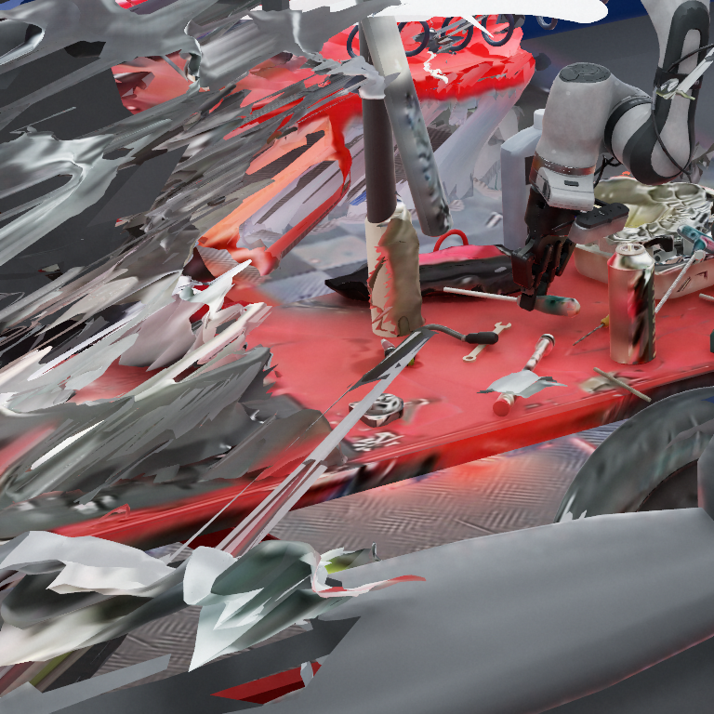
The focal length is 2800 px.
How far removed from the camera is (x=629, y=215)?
4.283 meters

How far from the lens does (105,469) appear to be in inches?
141.66

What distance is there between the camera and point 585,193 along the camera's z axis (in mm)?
3887

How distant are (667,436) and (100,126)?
2.838 ft

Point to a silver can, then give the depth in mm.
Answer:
[627,343], 3878 mm

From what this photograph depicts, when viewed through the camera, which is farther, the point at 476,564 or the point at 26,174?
the point at 26,174

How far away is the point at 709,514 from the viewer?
2.361 m

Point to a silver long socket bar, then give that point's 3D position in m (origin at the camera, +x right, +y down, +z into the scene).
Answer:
[541,350], at (0.258, -0.010, 3.917)

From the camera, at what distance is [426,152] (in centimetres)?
370.0

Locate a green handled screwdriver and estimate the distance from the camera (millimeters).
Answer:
[570, 305], 3985 millimeters

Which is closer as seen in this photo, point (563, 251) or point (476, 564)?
point (476, 564)

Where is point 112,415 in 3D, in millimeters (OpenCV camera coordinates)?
(-310, 74, 3560)

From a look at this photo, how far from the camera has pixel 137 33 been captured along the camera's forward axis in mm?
3447

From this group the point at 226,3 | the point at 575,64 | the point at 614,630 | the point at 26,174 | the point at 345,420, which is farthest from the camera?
the point at 575,64

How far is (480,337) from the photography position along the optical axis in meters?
3.971

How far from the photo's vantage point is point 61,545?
7.690 ft

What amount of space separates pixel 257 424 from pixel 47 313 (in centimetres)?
34.8

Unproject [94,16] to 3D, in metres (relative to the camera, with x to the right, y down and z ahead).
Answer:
(-0.320, -0.416, 3.420)

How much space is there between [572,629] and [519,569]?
3.40 inches

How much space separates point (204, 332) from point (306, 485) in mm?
1277
